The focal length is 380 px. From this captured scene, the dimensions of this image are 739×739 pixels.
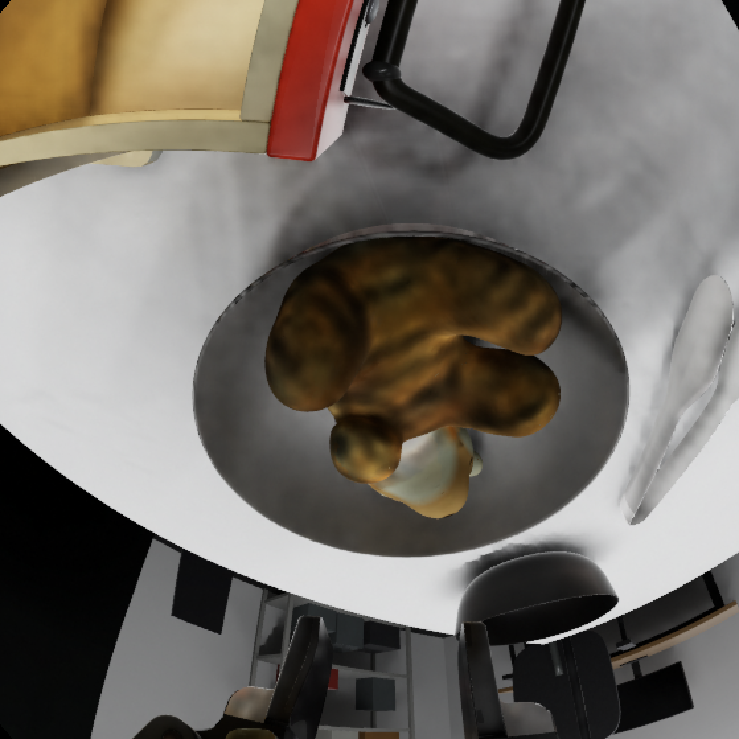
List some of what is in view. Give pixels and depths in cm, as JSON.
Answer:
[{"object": "brown striped toy tiger", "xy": [411, 444], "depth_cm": 17.4}, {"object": "black dish", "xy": [546, 590], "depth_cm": 25.6}]

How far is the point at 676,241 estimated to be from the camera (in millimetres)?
137

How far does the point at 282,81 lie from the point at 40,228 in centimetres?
21.0

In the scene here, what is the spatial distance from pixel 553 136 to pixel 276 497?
0.681 feet

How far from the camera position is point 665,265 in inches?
5.71

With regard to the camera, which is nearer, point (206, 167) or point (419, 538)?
point (206, 167)

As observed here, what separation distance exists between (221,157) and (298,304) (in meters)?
0.10

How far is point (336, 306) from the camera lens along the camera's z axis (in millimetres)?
100

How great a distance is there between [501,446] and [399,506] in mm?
68

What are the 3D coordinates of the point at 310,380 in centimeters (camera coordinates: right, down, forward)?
(-1.4, 0.3, 9.1)

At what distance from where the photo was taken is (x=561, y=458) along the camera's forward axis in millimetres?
167

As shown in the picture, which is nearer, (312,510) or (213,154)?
(213,154)

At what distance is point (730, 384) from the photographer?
16.5 centimetres

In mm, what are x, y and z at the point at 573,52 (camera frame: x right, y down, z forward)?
(74, -126, 97)

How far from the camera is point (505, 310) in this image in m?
0.10

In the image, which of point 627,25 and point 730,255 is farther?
point 730,255

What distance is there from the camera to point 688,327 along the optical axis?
0.15 m

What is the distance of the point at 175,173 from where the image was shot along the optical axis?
0.14 metres
